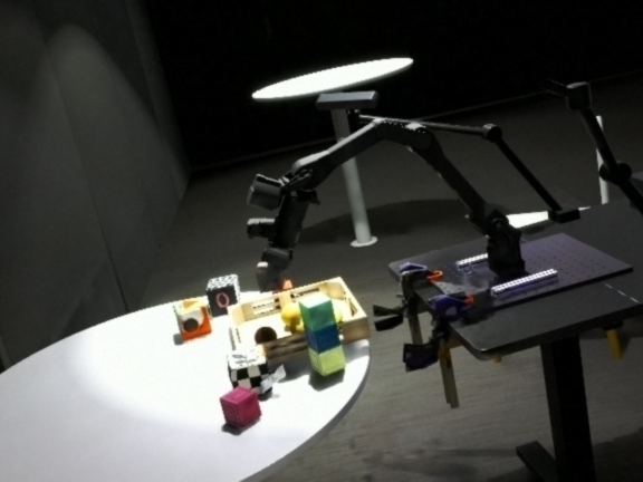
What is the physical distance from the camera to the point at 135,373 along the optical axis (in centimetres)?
179.3

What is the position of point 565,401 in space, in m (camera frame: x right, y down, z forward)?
(0.589, 0.388, 1.903)

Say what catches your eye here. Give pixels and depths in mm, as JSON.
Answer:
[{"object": "yellow green toy block", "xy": [324, 364], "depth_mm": 1584}, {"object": "crimson cube", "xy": [245, 412], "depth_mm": 1461}]

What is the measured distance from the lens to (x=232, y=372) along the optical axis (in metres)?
1.54

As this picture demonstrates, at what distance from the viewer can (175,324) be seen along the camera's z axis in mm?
2033

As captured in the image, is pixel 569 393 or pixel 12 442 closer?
pixel 12 442

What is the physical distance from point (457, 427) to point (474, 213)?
43.84 inches

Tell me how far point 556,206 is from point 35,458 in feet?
4.69

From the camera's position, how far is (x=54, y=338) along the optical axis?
2893 mm

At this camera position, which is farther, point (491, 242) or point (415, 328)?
point (415, 328)

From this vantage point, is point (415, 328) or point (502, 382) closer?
point (415, 328)

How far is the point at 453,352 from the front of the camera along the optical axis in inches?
121.67

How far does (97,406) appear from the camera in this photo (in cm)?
166.9

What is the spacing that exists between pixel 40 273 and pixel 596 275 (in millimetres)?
2048

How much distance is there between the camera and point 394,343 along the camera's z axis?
3.27 meters

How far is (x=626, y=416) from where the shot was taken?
246.7cm

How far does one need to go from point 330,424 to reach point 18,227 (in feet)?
5.90

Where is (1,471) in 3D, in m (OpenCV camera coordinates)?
(-0.626, 0.451, 1.488)
